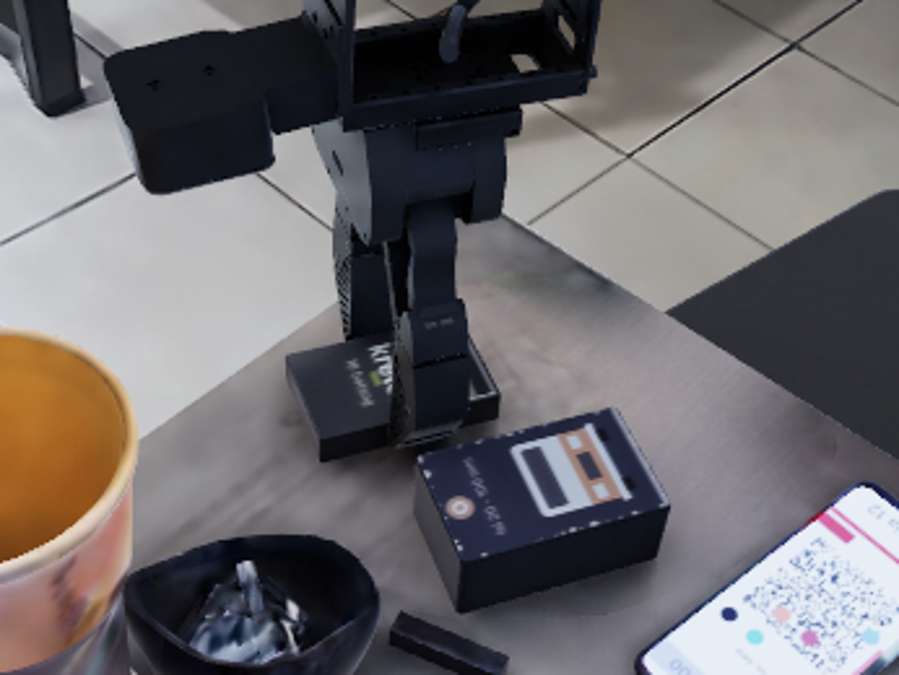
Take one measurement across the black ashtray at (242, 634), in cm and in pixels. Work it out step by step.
True span ~ 9.0 cm
Endpoints: (153, 670), (373, 582)
Span in the image = sqrt((373 - 153)**2 + (670 - 582)**2) = 237 px
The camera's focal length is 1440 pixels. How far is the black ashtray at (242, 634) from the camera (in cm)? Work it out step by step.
Distance from the camera = focal length * true span / span in the image = 1440 * 9.0 / 237 = 54.7 cm
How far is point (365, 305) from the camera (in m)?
0.666
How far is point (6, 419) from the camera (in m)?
0.473
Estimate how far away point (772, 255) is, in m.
1.149
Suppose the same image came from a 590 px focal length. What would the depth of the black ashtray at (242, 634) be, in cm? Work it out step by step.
Distance from the camera = focal length * true span / span in the image = 590 * 9.0 / 237 = 22.4 cm
